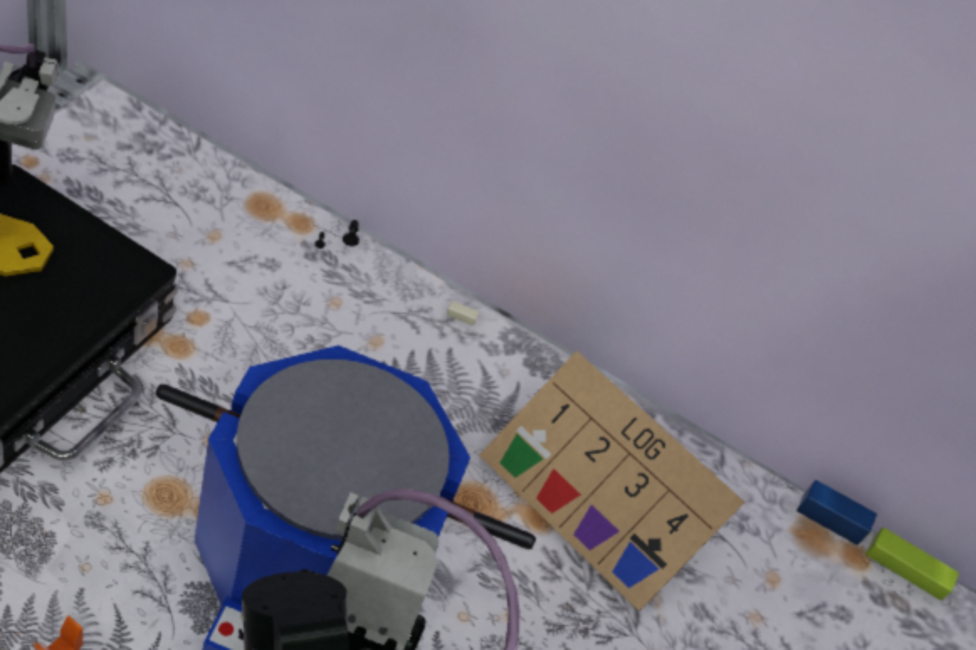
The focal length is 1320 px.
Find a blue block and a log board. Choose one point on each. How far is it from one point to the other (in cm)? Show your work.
Blue block: pixel (857, 523), depth ≈ 119.4 cm
Log board: pixel (662, 519), depth ≈ 112.6 cm
Offset across the image ≈ 19.1 cm
Depth offset = 119.4 − 112.6 = 6.8 cm
Distance = √(offset across the image² + depth offset²) = √(19.1² + 6.8²) = 20.3 cm
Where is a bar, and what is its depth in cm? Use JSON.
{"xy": [188, 405], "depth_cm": 101.0}
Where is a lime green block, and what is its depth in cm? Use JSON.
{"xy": [913, 558], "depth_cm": 118.8}
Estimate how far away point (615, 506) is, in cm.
114.2
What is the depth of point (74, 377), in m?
1.113
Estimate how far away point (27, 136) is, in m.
1.002
